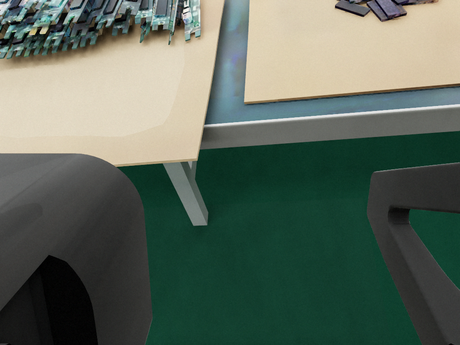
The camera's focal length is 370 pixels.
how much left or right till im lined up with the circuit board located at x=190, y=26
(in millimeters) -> 28 mm left
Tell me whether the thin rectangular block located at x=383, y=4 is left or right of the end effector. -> right
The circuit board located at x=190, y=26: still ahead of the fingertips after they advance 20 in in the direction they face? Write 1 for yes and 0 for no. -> 0
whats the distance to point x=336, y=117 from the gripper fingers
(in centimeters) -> 16.4 cm
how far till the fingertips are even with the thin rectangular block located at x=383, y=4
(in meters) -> 0.223 m
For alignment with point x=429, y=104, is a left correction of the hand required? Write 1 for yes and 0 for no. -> 0
